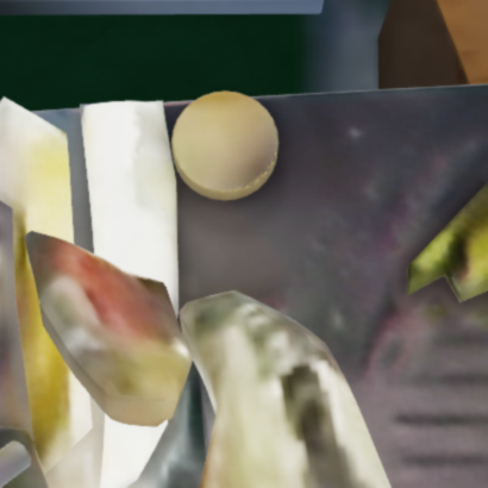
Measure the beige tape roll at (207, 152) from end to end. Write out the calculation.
True size: about 6.1 cm
Edge pixels: (224, 91), (224, 199)
Size in the image = 199 - 91 = 108 px
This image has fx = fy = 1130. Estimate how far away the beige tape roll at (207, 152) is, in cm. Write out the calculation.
Depth = focal length * true size / size in the image = 1130 * 6.1 / 108 = 63.8 cm
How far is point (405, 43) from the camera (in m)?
1.20
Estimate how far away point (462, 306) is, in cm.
61.6
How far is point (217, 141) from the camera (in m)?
0.63
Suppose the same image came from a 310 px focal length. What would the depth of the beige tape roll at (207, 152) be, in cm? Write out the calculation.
Depth = focal length * true size / size in the image = 310 * 6.1 / 108 = 17.5 cm
